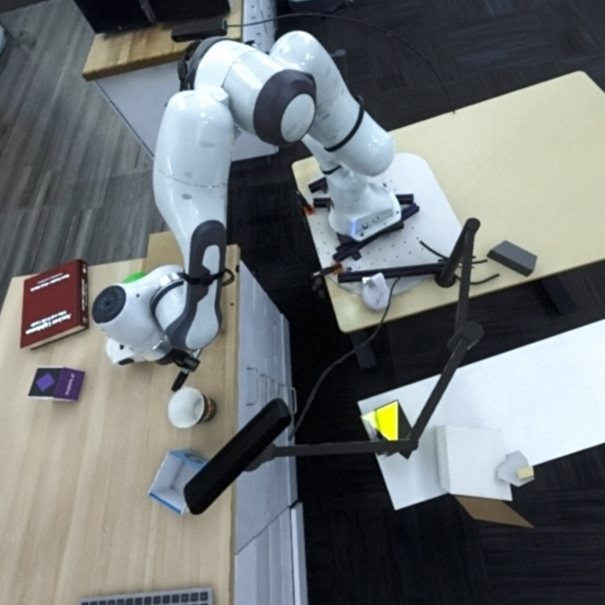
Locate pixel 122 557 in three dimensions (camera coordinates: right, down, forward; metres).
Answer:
(-0.408, 0.569, 0.837)

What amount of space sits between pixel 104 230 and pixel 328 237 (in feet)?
6.342

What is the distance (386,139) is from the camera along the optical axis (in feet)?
2.261

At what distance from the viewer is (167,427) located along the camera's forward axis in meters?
0.917

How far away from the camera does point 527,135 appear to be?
111.4cm

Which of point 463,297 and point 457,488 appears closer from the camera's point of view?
point 463,297

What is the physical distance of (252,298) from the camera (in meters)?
1.192

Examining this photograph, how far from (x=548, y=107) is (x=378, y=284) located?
93.7 cm

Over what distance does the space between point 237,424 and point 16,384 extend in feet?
2.254

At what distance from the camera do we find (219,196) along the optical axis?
514mm

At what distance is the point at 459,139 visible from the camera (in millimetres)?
1158

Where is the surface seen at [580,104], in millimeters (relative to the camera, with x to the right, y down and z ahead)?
(953, -685, 1114)

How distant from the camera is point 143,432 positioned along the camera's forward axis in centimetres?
92.2

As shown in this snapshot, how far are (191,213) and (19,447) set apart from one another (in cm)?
92.6

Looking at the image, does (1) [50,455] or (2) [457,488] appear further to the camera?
(1) [50,455]

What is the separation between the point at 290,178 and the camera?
221.6cm

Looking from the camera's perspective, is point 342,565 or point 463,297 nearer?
point 463,297
